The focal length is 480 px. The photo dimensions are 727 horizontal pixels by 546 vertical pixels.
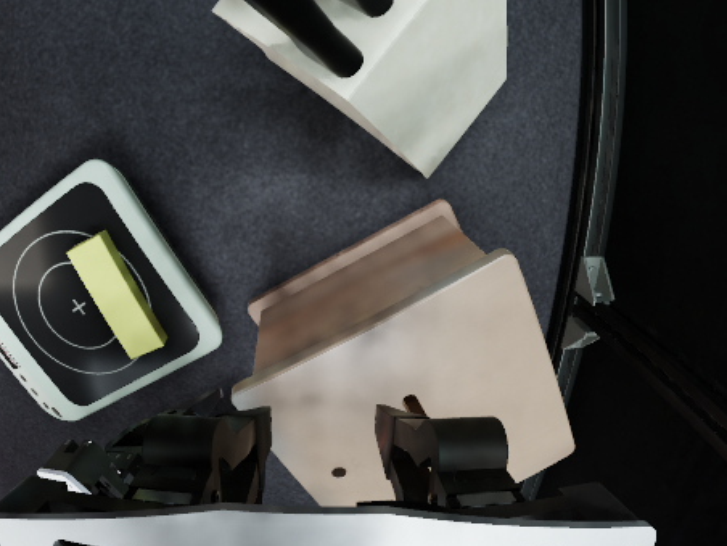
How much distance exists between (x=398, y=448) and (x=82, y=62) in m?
0.282

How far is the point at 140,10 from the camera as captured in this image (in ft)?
0.786

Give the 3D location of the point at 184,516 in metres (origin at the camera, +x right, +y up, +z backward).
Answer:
(-0.030, -0.042, -0.072)

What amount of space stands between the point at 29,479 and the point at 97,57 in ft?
0.838

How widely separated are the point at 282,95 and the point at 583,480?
387mm

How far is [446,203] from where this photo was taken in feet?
0.993

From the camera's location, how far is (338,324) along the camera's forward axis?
0.245m

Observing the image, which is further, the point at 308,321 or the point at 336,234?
the point at 336,234

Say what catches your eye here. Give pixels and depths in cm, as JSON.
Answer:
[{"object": "yellow block", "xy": [110, 266], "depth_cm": 25.0}]

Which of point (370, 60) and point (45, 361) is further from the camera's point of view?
point (45, 361)

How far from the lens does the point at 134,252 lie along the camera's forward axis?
262 millimetres

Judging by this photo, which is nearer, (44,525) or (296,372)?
(44,525)

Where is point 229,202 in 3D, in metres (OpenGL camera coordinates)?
(-0.084, 0.045, -0.293)

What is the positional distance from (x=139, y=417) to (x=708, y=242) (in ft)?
1.386

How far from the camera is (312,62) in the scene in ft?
0.463

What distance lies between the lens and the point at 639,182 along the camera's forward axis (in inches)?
11.91

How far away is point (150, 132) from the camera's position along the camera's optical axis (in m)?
0.269

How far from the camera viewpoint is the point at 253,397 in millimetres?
219
